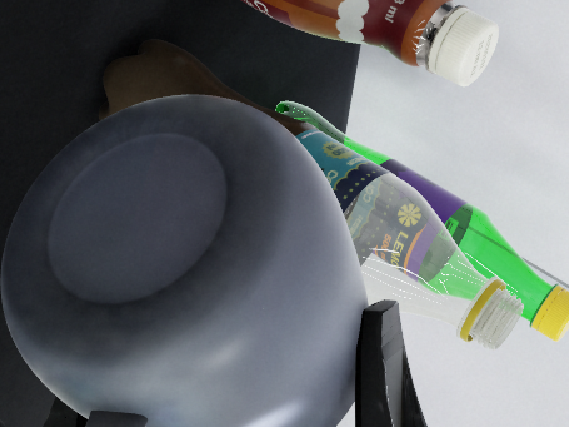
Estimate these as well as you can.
Judging by depth only, is the surface at column 120, row 100 nearer to the viewer than the blue-gray mug @ column 161, row 261? Answer yes or no.
Answer: no
Checking: how far is the surface at column 130, row 297 from my camera right now (centimetres)? Answer in a sentence.
Answer: Its depth is about 20.1 cm.
The surface at column 305, row 292 — depth (centimetres)? Answer in a sentence.
Answer: It's 20.3 cm away.
How far off is the surface at column 283, row 216 from whoever took this picture (centimetres)? Answer in a sentence.
Answer: It's roughly 20.2 cm from the lens.
